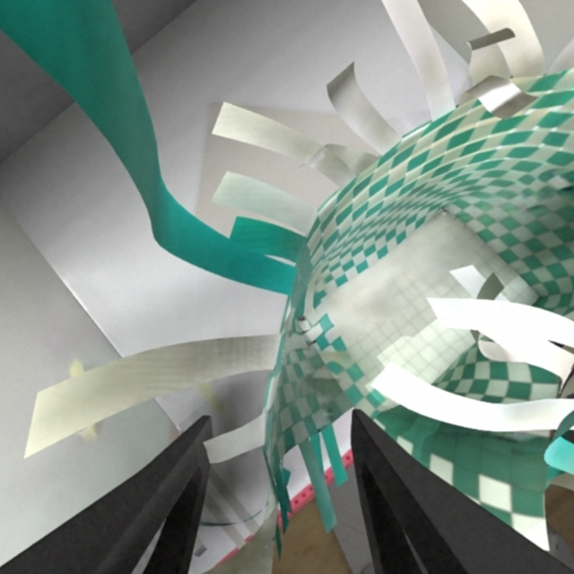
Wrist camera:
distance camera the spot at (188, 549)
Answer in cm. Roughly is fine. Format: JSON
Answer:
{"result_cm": 9}
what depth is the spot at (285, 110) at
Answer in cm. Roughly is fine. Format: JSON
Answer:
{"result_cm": 31}
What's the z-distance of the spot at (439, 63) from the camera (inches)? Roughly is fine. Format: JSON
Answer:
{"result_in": 5}
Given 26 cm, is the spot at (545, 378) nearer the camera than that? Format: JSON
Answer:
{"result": true}
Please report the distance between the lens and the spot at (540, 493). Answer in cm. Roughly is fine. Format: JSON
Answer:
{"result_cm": 17}
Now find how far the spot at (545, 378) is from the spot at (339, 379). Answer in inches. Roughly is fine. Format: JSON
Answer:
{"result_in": 6}
